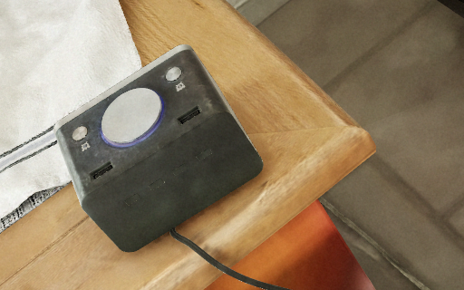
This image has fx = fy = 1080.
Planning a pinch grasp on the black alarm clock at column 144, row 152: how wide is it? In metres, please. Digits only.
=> 0.099
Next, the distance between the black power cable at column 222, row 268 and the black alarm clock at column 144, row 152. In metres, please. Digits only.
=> 0.084
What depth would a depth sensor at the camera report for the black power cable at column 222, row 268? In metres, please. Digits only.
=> 0.627
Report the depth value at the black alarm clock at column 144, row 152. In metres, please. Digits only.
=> 0.601
